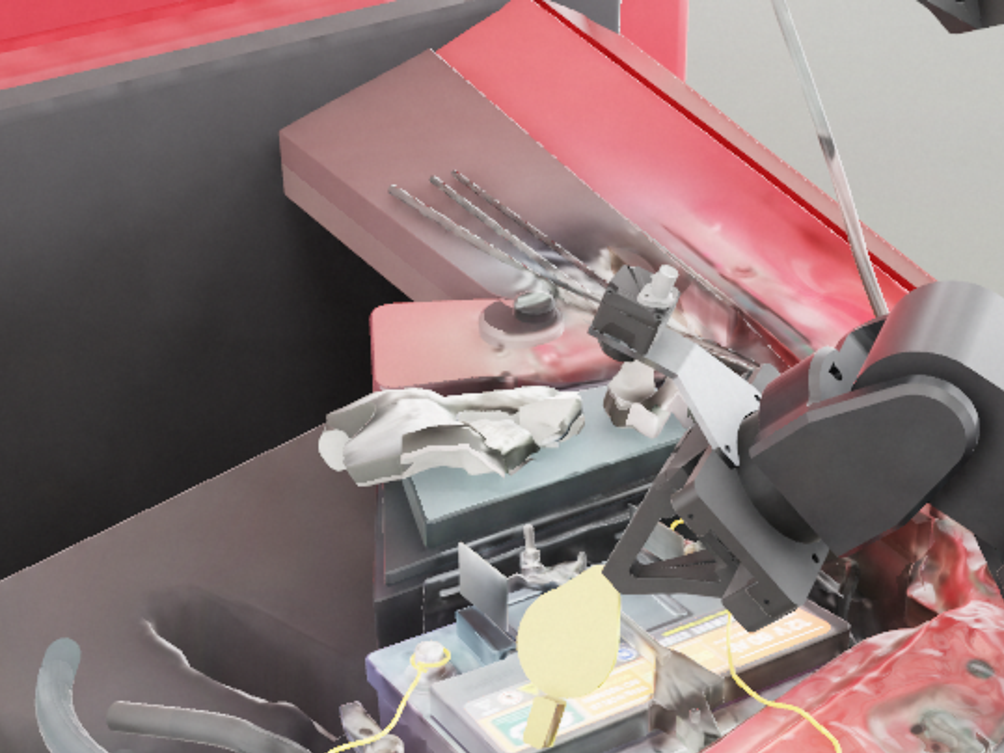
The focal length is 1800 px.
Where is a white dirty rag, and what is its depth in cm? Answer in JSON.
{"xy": [541, 416], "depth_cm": 110.4}
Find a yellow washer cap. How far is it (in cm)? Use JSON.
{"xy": [578, 638], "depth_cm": 87.6}
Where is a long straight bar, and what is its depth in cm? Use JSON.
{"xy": [863, 254], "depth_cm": 106.0}
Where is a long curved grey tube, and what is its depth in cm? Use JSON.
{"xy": [207, 731], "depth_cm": 101.0}
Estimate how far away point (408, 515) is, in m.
1.110
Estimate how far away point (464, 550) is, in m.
1.018
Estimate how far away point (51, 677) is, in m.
1.059
